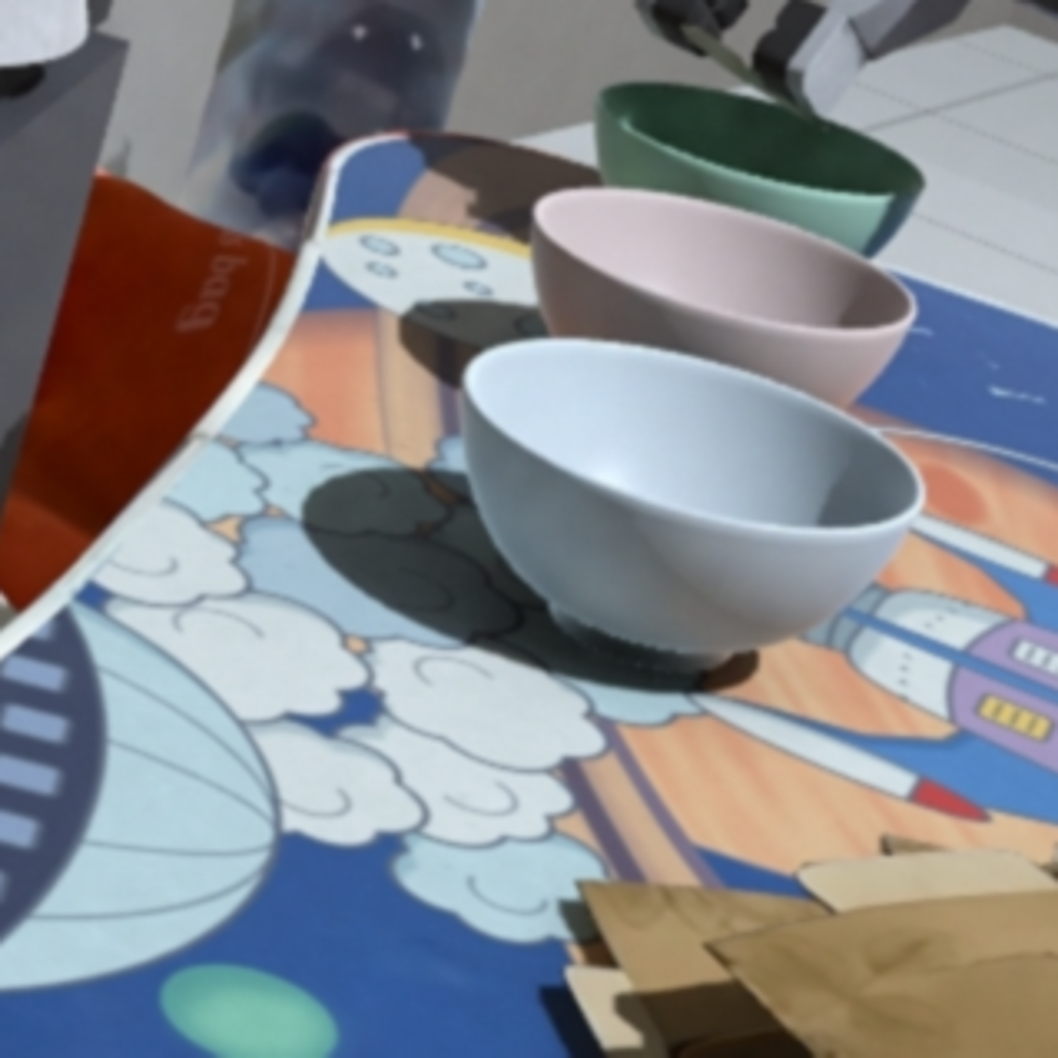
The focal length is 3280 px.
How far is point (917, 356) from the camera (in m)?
0.727
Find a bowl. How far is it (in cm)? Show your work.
Pixel: (671, 462)
Edges: (461, 441), (875, 579)
Apparent span = sqrt((875 - 461)^2 + (579 - 441)^2) = 436 px
Physical span: about 6.7 cm
Distance = focal length * physical span / apparent span = 3280 * 6.7 / 436 = 50.4 cm
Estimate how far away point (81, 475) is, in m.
0.933
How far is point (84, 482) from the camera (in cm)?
93.2
